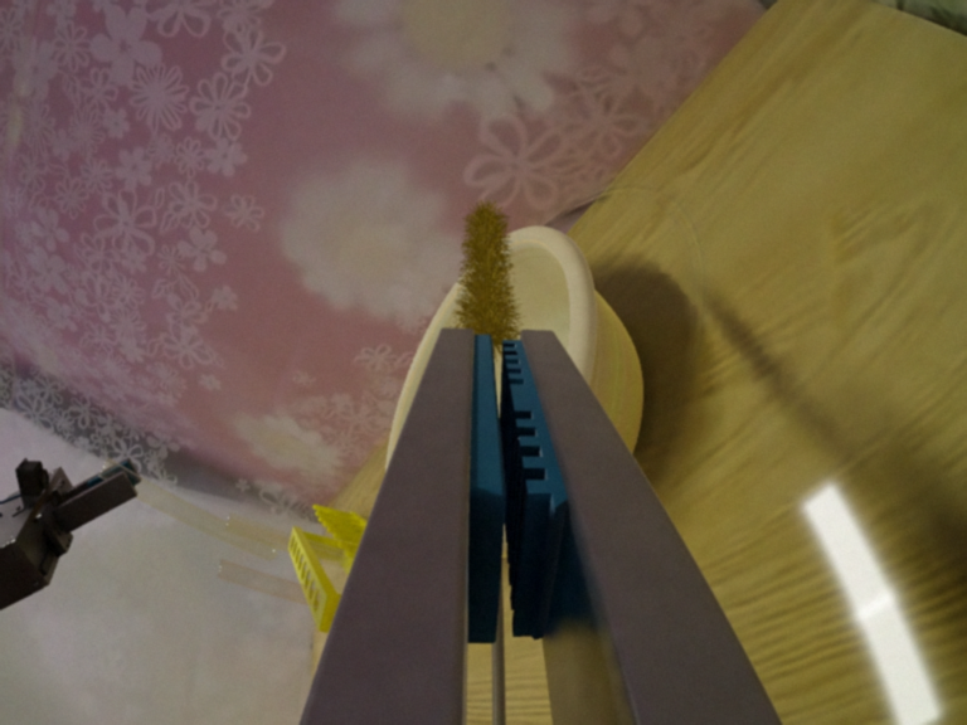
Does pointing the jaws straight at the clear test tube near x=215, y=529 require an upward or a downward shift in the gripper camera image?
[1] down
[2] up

1

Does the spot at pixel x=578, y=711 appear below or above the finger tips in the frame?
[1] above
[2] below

2

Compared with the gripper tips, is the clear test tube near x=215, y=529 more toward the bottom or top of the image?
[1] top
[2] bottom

2

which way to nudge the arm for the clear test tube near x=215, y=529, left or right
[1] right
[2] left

2

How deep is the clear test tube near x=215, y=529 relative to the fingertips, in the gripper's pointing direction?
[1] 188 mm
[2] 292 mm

1

